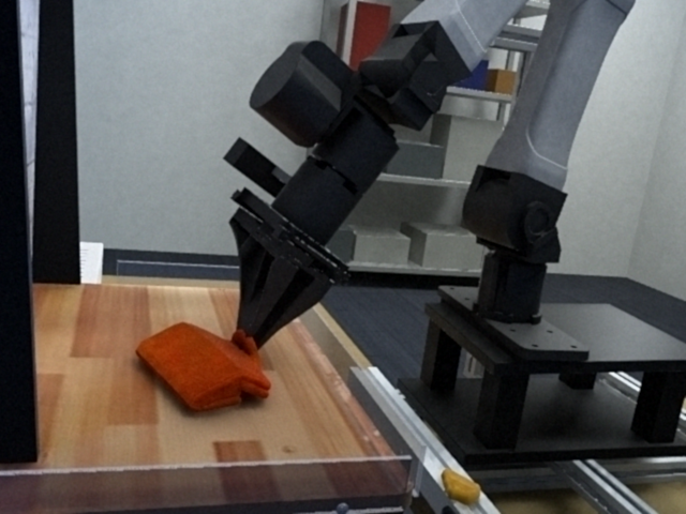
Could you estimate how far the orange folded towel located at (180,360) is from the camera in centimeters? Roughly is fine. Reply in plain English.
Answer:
Close to 49 centimeters.
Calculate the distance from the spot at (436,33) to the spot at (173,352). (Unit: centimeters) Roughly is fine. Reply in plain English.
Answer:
32 centimeters
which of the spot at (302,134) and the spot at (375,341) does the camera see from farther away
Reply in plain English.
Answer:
I think the spot at (375,341).
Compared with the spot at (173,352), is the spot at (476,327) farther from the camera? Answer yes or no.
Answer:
yes
